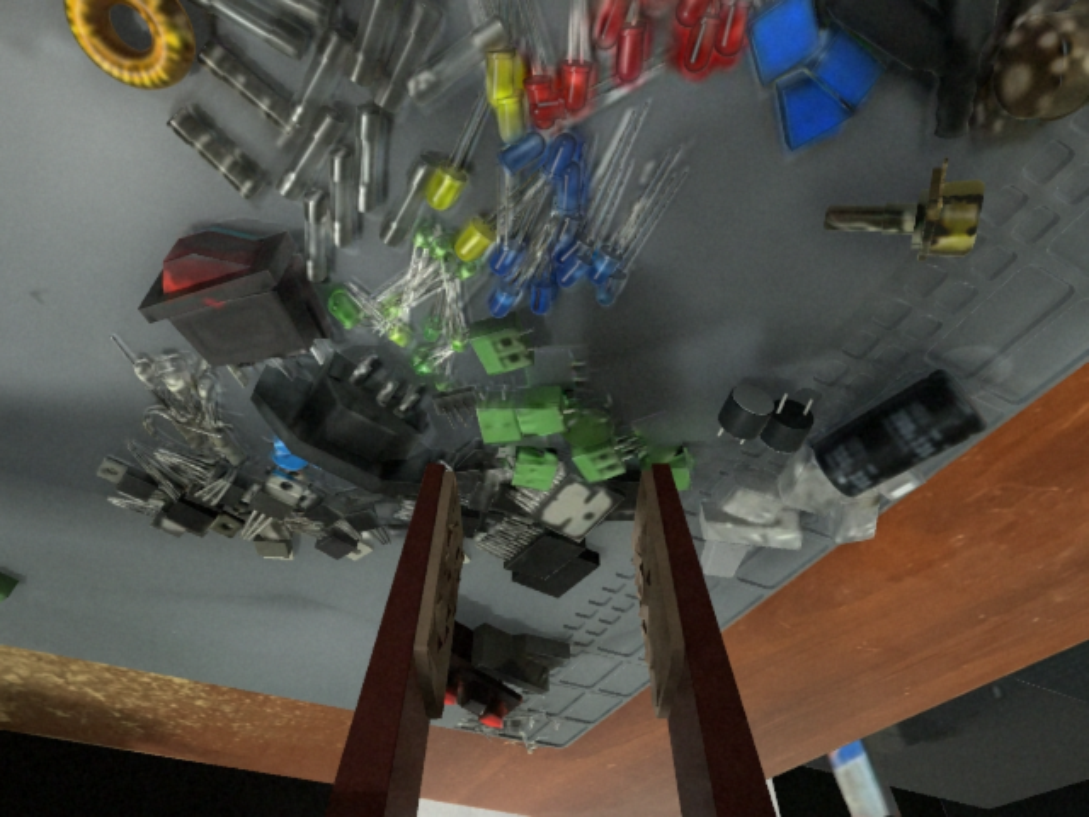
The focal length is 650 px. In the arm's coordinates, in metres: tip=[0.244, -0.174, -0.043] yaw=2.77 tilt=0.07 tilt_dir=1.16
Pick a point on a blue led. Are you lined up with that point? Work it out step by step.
Blue led: at (504, 300)
Going straight down, the gripper lands at: (547, 364)
Offset right in the picture ≈ -0.010 m
Offset up in the picture ≈ 0.023 m
Picture right, in the arm's axes = (cos(yaw), sin(yaw)) = (cos(2.77), sin(2.77)) = (-0.932, 0.363)
Picture up, in the arm's axes = (-sin(yaw), cos(yaw)) = (-0.363, -0.932)
Move = offset right × picture right + offset up × picture up = -0.010 × (-0.932, 0.363) + 0.023 × (-0.363, -0.932) = (0.001, -0.025) m
Target = tip + move = (0.244, -0.174) + (0.001, -0.025) = (0.245, -0.199) m
Distance to move = √(0.001² + (-0.025)²) = 0.025 m
Lined up (within 0.02 m)? 0.025 ≥ 0.02, so no
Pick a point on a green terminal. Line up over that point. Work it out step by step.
Green terminal: at (494, 341)
Going straight down, the gripper lands at: (547, 364)
Offset right in the picture ≈ -0.013 m
Offset up in the picture ≈ 0.013 m
Picture right, in the arm's axes = (cos(yaw), sin(yaw)) = (cos(2.77), sin(2.77)) = (-0.932, 0.363)
Picture up, in the arm's axes = (-sin(yaw), cos(yaw)) = (-0.363, -0.932)
Move = offset right × picture right + offset up × picture up = -0.013 × (-0.932, 0.363) + 0.013 × (-0.363, -0.932) = (0.007, -0.017) m
Target = tip + move = (0.244, -0.174) + (0.007, -0.017) = (0.251, -0.191) m
Distance to move = √(0.007² + (-0.017)²) = 0.018 m
Lined up before moving (within 0.02 m)? 0.018 < 0.02, so yes
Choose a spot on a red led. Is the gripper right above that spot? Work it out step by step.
Red led: at (572, 80)
Going straight down, the gripper lands at: (547, 364)
Offset right in the picture ≈ 0.004 m
Offset up in the picture ≈ 0.070 m
Picture right, in the arm's axes = (cos(yaw), sin(yaw)) = (cos(2.77), sin(2.77)) = (-0.932, 0.363)
Picture up, in the arm's axes = (-sin(yaw), cos(yaw)) = (-0.363, -0.932)
Move = offset right × picture right + offset up × picture up = 0.004 × (-0.932, 0.363) + 0.070 × (-0.363, -0.932) = (-0.029, -0.064) m
Target = tip + move = (0.244, -0.174) + (-0.029, -0.064) = (0.215, -0.238) m
Distance to move = √((-0.029)² + (-0.064)²) = 0.070 m
Lined up (within 0.02 m)? 0.070 ≥ 0.02, so no
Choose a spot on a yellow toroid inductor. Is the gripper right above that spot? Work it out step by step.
Yellow toroid inductor: at (133, 63)
Going straight down, the gripper lands at: (547, 364)
Offset right in the picture ≈ -0.074 m
Offset up in the picture ≈ 0.073 m
Picture right, in the arm's axes = (cos(yaw), sin(yaw)) = (cos(2.77), sin(2.77)) = (-0.932, 0.363)
Picture up, in the arm's axes = (-sin(yaw), cos(yaw)) = (-0.363, -0.932)
Move = offset right × picture right + offset up × picture up = -0.074 × (-0.932, 0.363) + 0.073 × (-0.363, -0.932) = (0.042, -0.095) m
Target = tip + move = (0.244, -0.174) + (0.042, -0.095) = (0.286, -0.269) m
Distance to move = √(0.042² + (-0.095)²) = 0.104 m
Lined up (within 0.02 m)? 0.104 ≥ 0.02, so no
